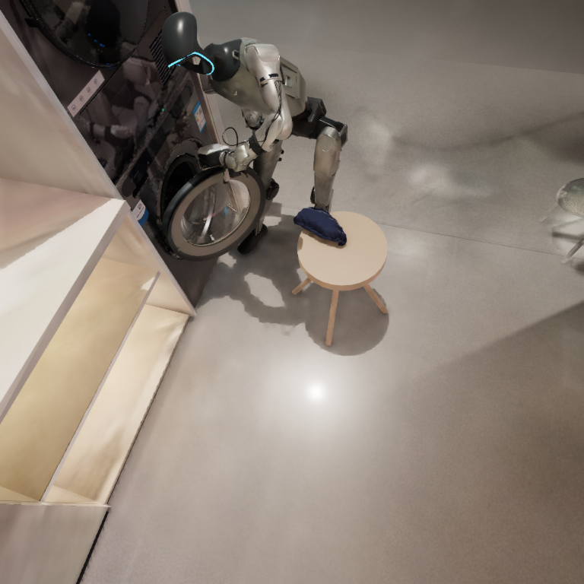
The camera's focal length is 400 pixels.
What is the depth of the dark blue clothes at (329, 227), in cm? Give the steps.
True size ≈ 20.5 cm
Opposite edges: (300, 211), (346, 236)
Size in pixels = √((346 − 300)² + (236 − 211)²) = 52 px
Depth = focal length × true size / size in pixels = 400 × 20.5 / 52 = 157.7 cm
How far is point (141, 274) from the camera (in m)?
1.555
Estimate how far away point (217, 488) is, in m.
1.579
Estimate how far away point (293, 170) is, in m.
2.361
